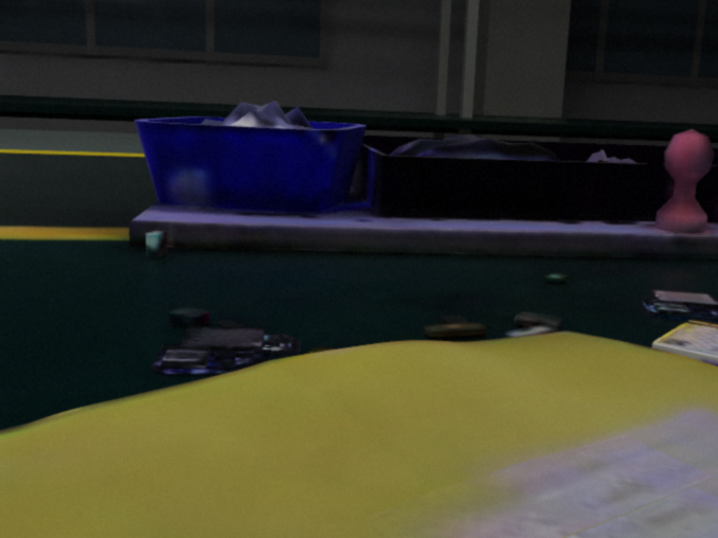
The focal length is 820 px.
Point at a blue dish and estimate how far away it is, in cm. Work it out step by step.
Pixel: (180, 178)
Opposite edges: (146, 160), (355, 168)
Apparent span = √((355 - 146)² + (168 - 160)²) = 209 px
Actual span ≈ 10.3 cm
Depth = focal length × actual span / apparent span = 820 × 10.3 / 209 = 40.4 cm
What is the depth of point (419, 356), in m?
0.189
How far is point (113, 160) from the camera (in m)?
0.736
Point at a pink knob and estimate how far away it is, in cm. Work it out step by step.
Pixel: (688, 148)
Opposite edges: (680, 232), (691, 129)
Apparent span = √((691 - 680)² + (232 - 129)²) = 104 px
Actual span ≈ 4.7 cm
Depth = focal length × actual span / apparent span = 820 × 4.7 / 104 = 37.1 cm
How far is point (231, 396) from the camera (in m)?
0.164
